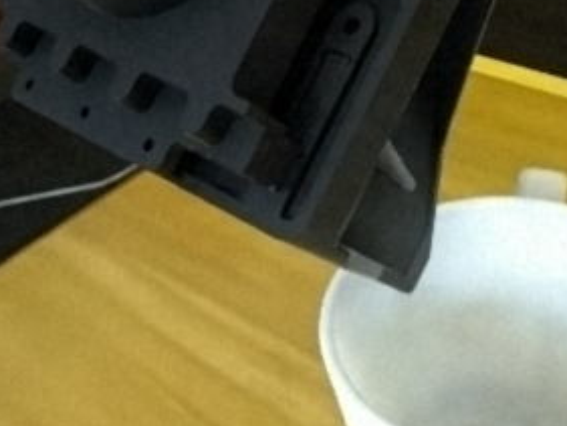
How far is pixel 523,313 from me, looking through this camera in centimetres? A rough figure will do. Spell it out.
twenty-five centimetres
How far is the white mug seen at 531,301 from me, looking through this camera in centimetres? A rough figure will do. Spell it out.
twenty-five centimetres
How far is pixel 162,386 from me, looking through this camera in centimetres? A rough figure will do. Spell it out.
thirty-one centimetres
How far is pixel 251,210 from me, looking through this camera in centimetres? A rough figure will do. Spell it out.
fourteen centimetres
